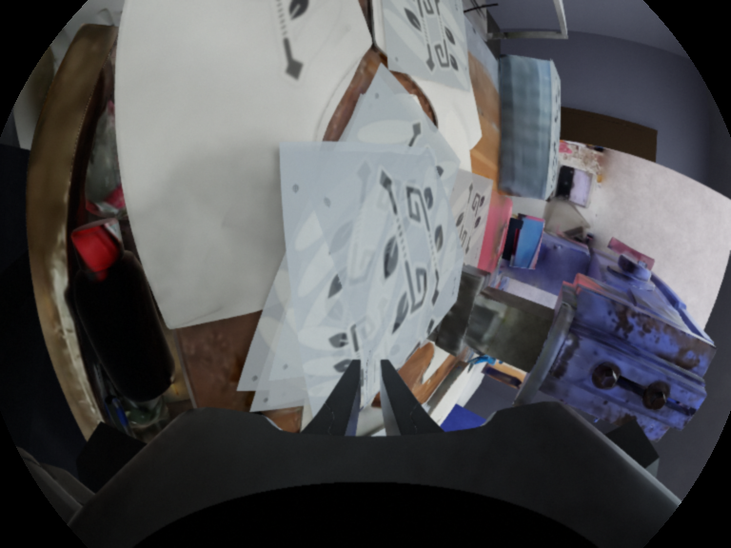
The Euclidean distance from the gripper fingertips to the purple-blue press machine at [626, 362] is 0.246 metres.
